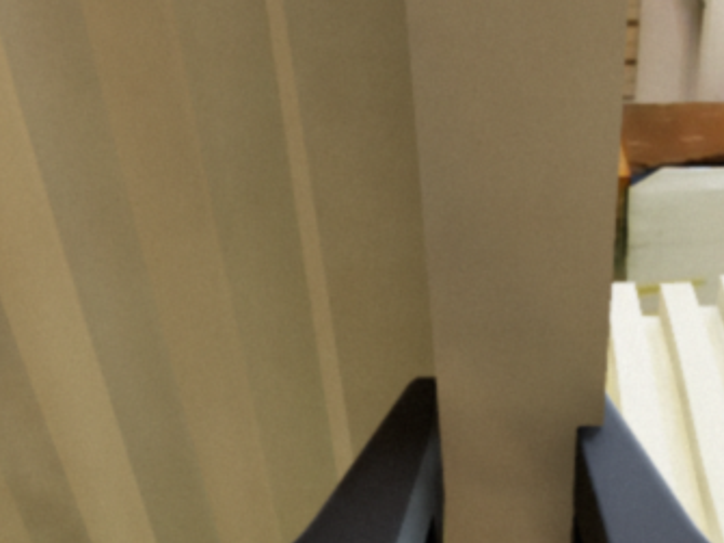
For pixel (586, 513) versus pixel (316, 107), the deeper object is pixel (316, 107).
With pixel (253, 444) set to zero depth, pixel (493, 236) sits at -15cm.
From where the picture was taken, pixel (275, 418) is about 22cm away.
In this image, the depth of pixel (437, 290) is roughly 8cm.
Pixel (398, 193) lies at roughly 12cm from the camera.
